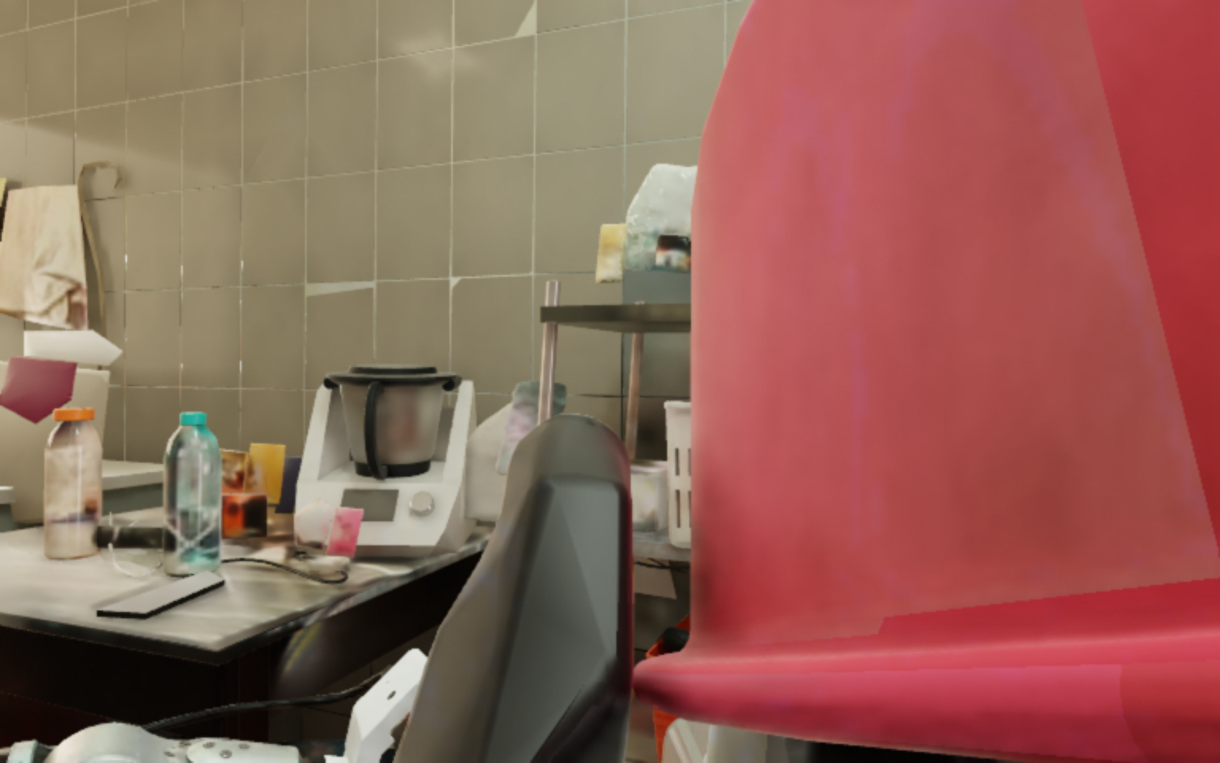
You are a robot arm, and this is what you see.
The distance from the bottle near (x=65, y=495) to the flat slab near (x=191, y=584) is 0.36 m.
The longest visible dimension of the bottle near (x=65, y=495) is 0.25 m.
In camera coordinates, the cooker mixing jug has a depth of 1.49 m.
